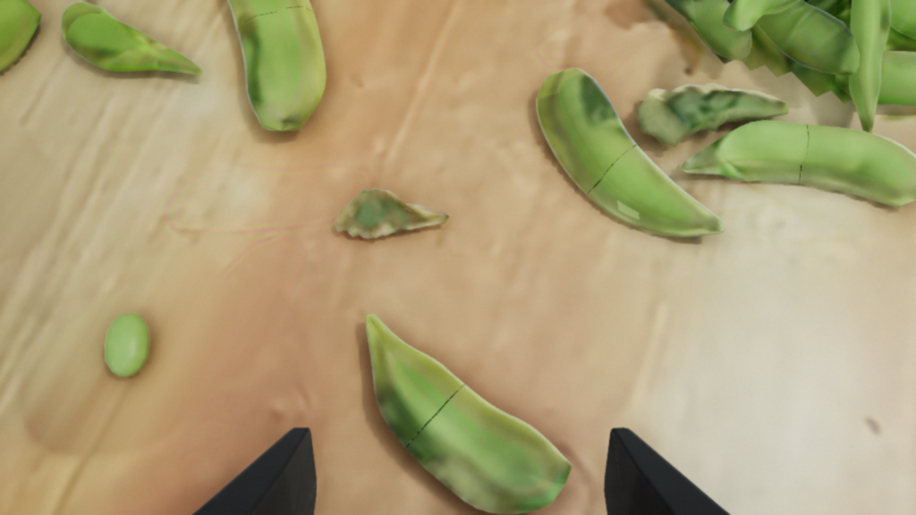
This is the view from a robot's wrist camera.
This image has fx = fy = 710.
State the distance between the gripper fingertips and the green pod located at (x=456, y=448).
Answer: Around 0.020 m, I'd say.
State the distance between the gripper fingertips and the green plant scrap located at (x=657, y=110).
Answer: Around 0.102 m, I'd say.
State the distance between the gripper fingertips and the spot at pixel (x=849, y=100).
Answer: Around 0.143 m, I'd say.
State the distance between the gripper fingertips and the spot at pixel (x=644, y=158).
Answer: Around 0.086 m, I'd say.
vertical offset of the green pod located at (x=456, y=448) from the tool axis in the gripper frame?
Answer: Move the gripper 0.012 m down.
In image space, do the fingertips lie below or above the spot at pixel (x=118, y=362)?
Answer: The fingertips appear below the spot at pixel (x=118, y=362) in the image.
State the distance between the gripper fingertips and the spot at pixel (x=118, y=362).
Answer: Around 0.079 m, I'd say.
